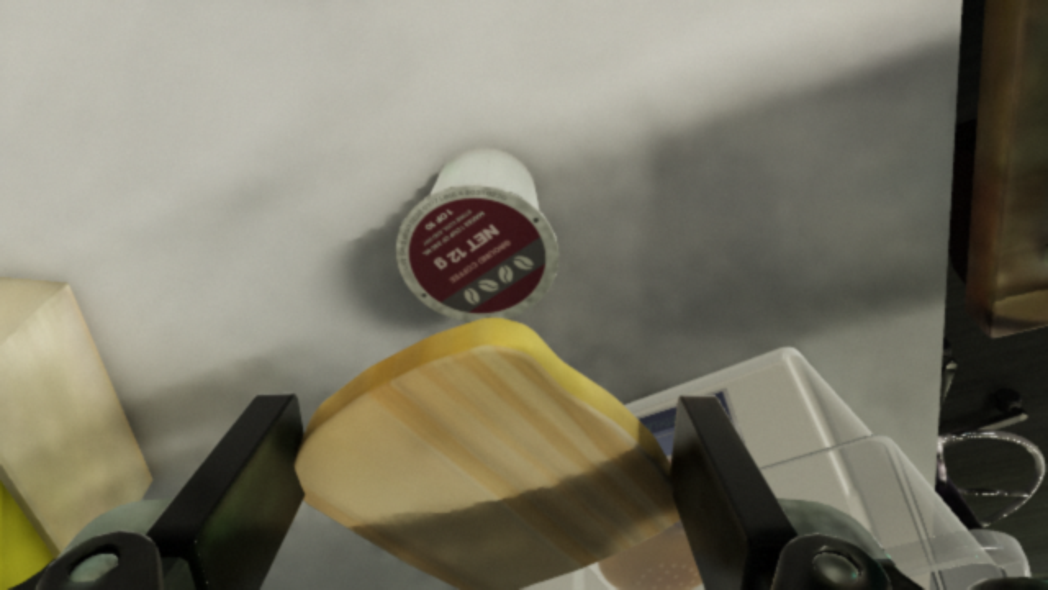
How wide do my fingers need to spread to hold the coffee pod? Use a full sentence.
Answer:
The real-world width of the coffee pod is close to 1.9 inches.
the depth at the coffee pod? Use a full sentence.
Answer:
The coffee pod lies at roughly 7.1 inches from the camera.
